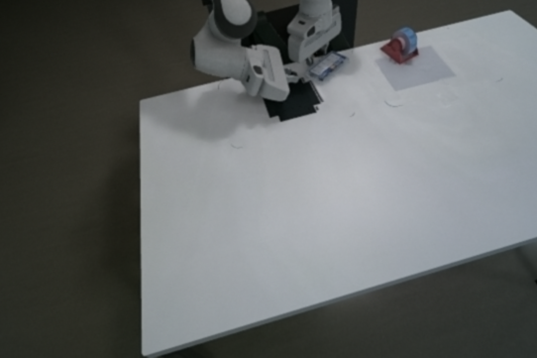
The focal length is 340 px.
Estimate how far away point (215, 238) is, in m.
0.728
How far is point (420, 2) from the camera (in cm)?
255.7
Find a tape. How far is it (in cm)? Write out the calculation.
Pixel: (400, 45)
Edge pixels: (392, 36), (414, 57)
Size in the image = sqrt((414 - 392)^2 + (57 - 36)^2) = 30 px
Actual size: about 9.2 cm
Depth = focal length * actual size / size in the image = 340 * 9.2 / 30 = 104.3 cm
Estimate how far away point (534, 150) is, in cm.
78.4
